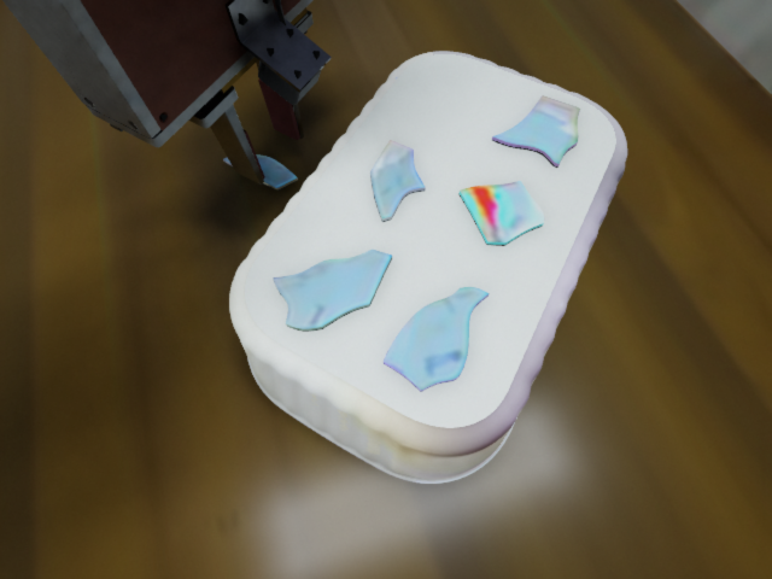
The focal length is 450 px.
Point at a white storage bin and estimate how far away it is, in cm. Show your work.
Position in the image: (457, 126)
Opposite edges: (329, 440), (515, 70)
Span in pixels = √((515 − 329)² + (440 − 70)²) = 414 px
Actual span ≈ 23.5 cm
Distance from the camera = focal length × actual span / span in pixels = 450 × 23.5 / 414 = 25.5 cm
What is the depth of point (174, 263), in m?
0.292
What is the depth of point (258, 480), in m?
0.235
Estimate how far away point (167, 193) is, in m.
0.316
